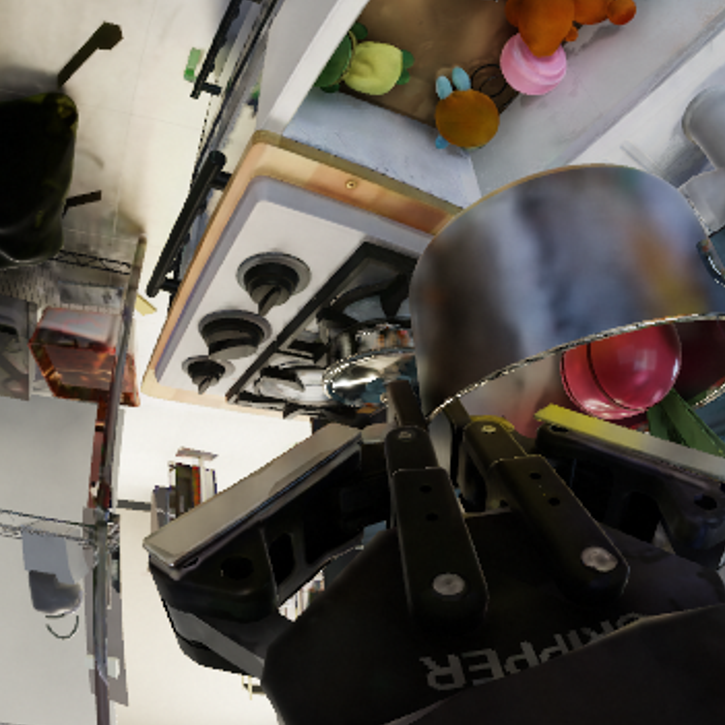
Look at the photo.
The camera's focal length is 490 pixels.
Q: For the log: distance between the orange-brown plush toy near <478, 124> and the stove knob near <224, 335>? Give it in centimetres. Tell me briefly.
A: I'd say 23.6 centimeters.
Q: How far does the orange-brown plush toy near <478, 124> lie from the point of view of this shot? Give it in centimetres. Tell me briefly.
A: It's about 29.2 centimeters away.
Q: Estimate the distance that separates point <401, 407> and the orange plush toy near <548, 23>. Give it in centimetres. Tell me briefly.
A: It's about 23.3 centimeters.
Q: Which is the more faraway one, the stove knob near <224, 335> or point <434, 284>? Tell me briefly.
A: the stove knob near <224, 335>
